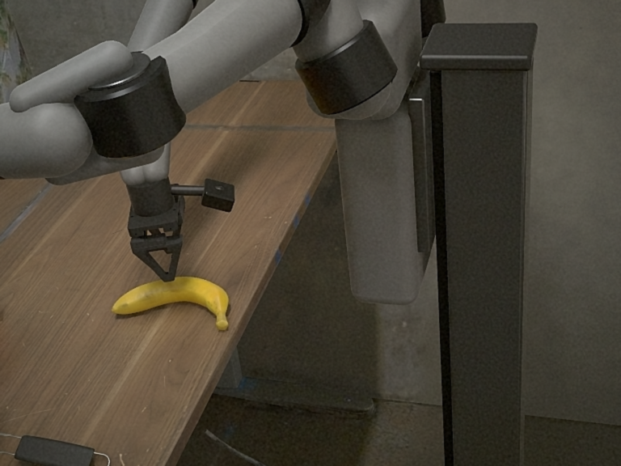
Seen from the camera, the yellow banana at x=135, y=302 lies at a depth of 130 cm.
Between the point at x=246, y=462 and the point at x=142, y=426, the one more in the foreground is the point at x=142, y=426.
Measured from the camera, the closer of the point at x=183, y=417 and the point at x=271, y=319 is the point at x=183, y=417.
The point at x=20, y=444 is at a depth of 108 cm.
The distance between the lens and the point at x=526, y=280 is 130 cm.
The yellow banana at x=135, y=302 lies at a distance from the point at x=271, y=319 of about 105 cm.
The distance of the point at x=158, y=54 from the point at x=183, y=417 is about 49 cm.
